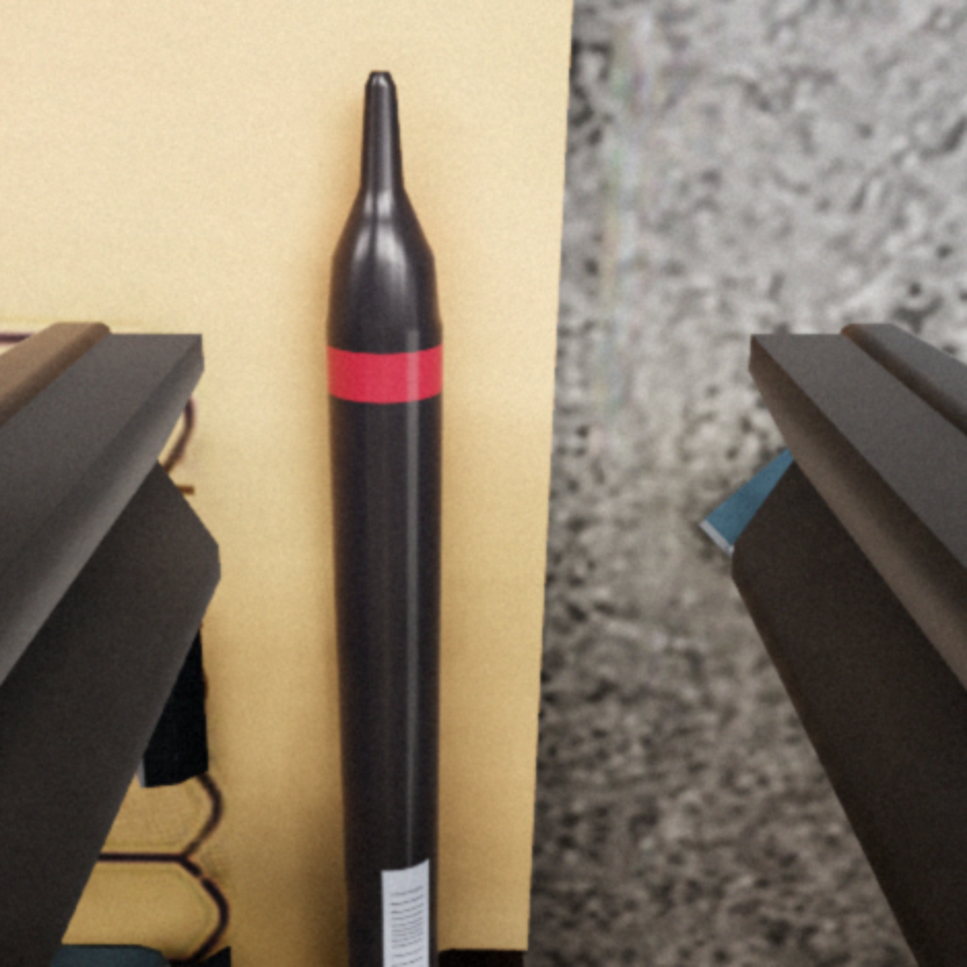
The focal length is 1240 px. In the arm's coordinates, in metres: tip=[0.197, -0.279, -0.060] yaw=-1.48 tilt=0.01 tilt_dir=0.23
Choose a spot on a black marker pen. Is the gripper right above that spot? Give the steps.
Black marker pen: pixel (396, 803)
Going straight down, the gripper lands at: (474, 356)
Gap right in the image ≈ -0.009 m
Gap up in the image ≈ -0.050 m
Image right, in the arm's axes = (cos(yaw), sin(yaw)) = (cos(-1.48), sin(-1.48)) = (0.091, -0.996)
Image up, in the arm's axes = (-sin(yaw), cos(yaw)) = (0.996, 0.091)
Move = gap right * image right + gap up * image up = -0.009 * (0.091, -0.996) + (-0.050) * (0.996, 0.091) = (-0.051, 0.004) m
Target = tip + move = (0.197, -0.279) + (-0.051, 0.004) = (0.146, -0.275) m
Distance to move = sqrt((-0.051)^2 + 0.004^2) = 0.051 m
Lined up (within 0.02 m)? 0.051 >= 0.02, so no
